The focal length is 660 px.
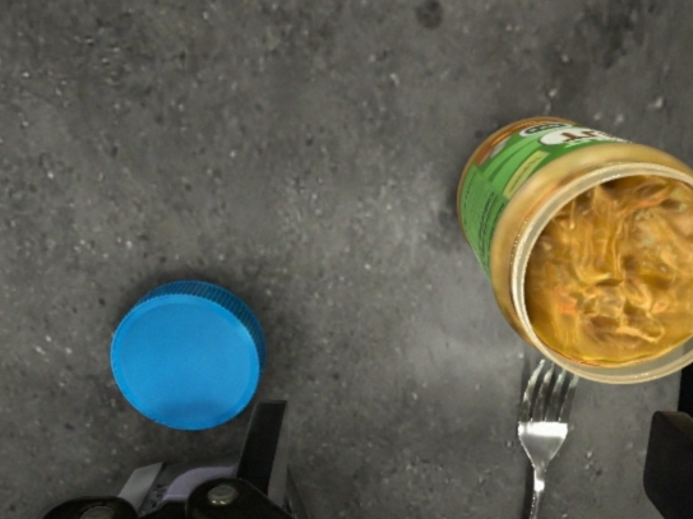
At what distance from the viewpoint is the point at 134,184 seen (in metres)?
0.31

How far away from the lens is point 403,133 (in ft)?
0.98

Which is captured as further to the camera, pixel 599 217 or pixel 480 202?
pixel 480 202

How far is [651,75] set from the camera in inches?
11.36

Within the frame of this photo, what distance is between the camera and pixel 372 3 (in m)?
0.28

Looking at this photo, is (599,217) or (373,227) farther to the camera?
(373,227)

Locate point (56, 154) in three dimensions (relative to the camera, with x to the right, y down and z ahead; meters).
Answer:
(-0.134, -0.048, 0.310)

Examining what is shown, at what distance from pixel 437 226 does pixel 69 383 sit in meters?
0.20

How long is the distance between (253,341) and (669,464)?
204mm

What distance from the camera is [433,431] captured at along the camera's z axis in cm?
34.5

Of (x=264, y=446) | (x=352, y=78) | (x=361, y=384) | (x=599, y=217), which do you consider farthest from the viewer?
(x=361, y=384)

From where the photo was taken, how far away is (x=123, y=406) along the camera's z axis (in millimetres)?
347

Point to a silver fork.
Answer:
(546,444)

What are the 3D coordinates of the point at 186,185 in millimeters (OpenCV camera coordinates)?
(-74, -35, 311)

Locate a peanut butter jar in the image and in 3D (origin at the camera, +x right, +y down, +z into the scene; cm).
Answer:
(557,265), at (6.6, 0.2, 20.5)

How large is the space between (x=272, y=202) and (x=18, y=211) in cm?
12.1

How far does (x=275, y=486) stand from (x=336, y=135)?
200 millimetres

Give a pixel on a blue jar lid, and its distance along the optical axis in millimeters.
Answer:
(194,369), 321 millimeters

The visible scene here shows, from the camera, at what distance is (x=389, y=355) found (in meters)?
0.33

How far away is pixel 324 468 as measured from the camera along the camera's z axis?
354 millimetres
